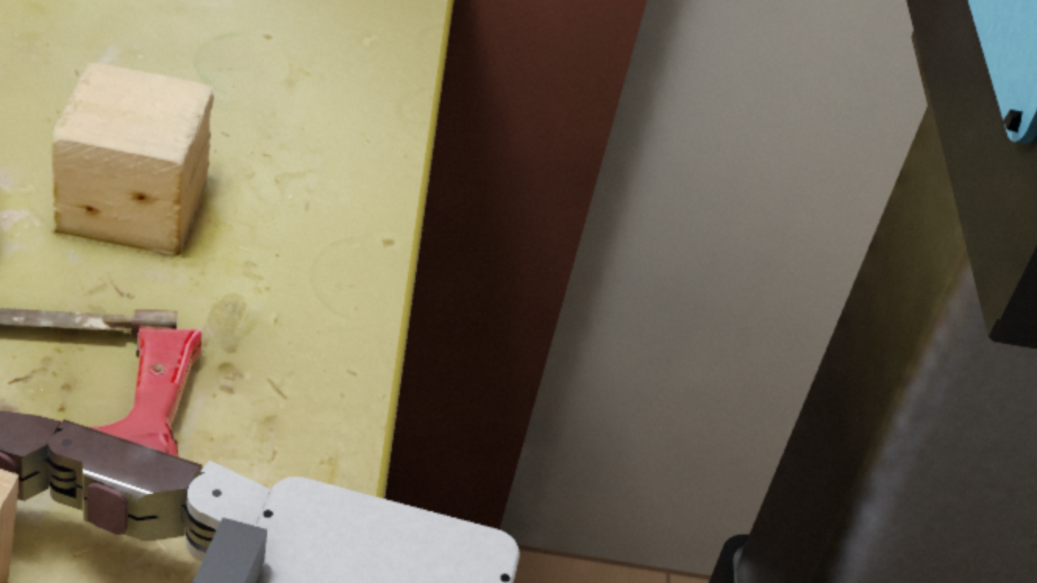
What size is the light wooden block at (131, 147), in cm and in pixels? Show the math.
Real span ≈ 10.9 cm
Edges: (113, 243), (146, 72)
Span in pixels = sqrt((146 - 113)^2 + (243 - 72)^2) = 174 px
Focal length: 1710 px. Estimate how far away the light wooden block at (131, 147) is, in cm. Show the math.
Distance from the camera = focal length * real span / span in pixels = 1710 * 10.9 / 174 = 107.1 cm
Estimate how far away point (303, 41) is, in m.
1.258
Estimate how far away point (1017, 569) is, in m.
0.786
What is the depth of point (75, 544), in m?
0.885
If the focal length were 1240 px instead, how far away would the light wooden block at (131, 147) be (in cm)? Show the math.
Distance from the camera = focal length * real span / span in pixels = 1240 * 10.9 / 174 = 77.7 cm
